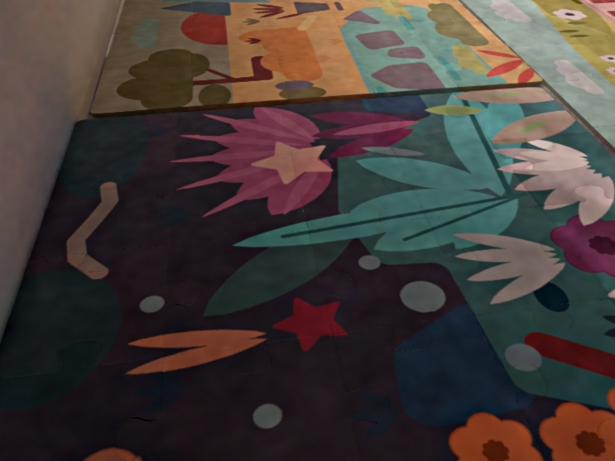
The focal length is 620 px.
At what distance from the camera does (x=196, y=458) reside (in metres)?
0.153

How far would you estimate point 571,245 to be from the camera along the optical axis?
0.214 metres

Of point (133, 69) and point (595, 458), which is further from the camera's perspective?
point (133, 69)

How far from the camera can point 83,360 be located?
179 mm

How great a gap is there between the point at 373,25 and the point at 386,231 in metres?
0.218

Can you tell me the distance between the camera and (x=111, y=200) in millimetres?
243

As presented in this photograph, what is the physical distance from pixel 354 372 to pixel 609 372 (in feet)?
0.231

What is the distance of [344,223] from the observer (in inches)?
8.94

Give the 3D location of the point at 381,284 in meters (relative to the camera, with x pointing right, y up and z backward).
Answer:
(0.024, -0.017, -0.201)

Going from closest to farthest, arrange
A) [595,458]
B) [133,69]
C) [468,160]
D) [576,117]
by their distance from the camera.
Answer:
[595,458] < [468,160] < [576,117] < [133,69]

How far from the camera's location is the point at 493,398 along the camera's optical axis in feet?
0.538

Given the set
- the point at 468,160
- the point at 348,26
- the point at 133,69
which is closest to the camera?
the point at 468,160

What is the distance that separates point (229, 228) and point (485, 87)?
0.561ft

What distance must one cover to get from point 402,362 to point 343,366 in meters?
0.017

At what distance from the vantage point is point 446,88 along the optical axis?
12.56 inches

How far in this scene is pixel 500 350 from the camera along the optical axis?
0.177 m

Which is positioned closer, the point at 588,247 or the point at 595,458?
the point at 595,458

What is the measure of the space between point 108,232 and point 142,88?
12.3 cm

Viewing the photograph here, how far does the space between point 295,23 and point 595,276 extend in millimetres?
269

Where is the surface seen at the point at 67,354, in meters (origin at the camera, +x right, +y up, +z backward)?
(-0.067, -0.035, -0.181)

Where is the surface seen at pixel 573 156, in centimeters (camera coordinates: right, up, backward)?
(11.4, 3.2, -26.2)

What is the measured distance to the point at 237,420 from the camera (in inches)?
6.37

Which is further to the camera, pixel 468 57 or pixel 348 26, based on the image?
pixel 348 26
